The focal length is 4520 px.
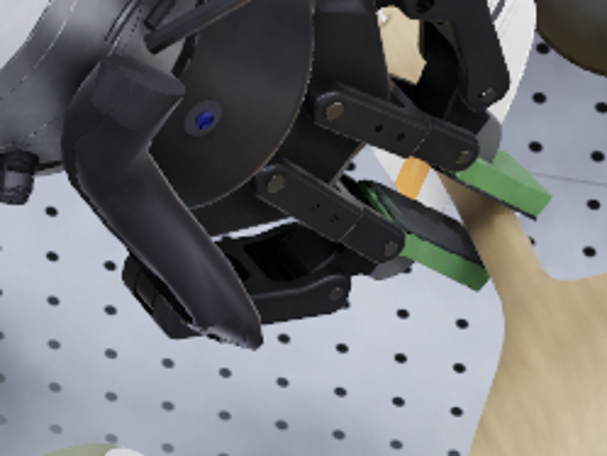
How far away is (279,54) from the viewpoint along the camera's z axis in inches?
45.18

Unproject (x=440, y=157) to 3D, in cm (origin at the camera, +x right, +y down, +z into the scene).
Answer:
(3.7, -1.9, 122.7)

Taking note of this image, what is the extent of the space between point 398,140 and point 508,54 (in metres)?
0.143

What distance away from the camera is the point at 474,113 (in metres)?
1.233

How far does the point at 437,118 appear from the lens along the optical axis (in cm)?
122.4

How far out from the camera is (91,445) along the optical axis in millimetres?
1887

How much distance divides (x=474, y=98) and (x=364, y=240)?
49 mm

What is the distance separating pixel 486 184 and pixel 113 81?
0.190 m

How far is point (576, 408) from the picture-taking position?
45.27 inches

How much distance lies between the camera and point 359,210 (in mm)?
1218

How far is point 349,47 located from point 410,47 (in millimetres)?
198

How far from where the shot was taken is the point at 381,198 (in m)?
1.246

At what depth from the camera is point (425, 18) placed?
1193 millimetres

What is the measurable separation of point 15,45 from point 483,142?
0.665 feet

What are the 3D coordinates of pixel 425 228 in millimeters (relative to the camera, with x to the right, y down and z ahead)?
(34, 0, 1253)

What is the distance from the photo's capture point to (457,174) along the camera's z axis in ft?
4.066

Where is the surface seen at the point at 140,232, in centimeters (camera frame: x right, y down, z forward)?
(-4.1, 0.1, 112.7)
